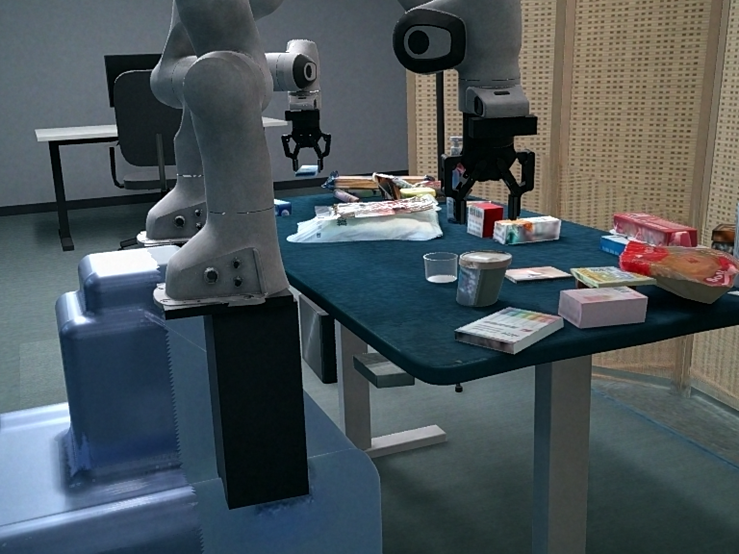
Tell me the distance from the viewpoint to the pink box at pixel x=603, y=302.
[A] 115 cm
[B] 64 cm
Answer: A
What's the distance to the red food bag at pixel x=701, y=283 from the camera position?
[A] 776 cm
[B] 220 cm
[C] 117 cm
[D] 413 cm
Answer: C
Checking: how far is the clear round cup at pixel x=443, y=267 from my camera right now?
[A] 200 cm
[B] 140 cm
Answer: B
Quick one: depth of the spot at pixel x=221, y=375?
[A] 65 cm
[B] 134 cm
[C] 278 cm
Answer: B
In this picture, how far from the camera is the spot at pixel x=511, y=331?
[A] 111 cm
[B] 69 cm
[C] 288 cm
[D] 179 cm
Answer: A
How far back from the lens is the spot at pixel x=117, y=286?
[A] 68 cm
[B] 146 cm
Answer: B
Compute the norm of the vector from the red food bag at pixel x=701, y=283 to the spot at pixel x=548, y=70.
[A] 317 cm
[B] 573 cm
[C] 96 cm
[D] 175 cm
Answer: D
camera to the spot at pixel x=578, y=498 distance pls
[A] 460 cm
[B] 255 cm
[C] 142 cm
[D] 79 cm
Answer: C
